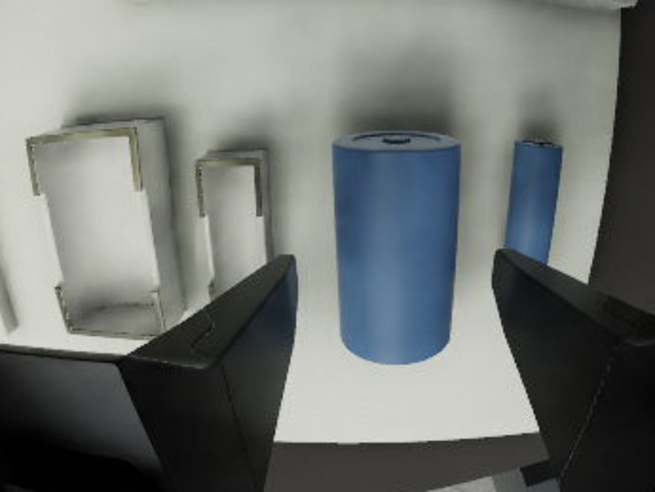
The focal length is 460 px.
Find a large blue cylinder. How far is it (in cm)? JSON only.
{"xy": [373, 194], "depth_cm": 10.4}
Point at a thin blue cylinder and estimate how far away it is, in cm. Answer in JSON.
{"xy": [530, 198], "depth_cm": 12.4}
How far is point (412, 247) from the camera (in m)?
0.108
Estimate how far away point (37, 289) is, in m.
0.148
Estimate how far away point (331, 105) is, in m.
0.128
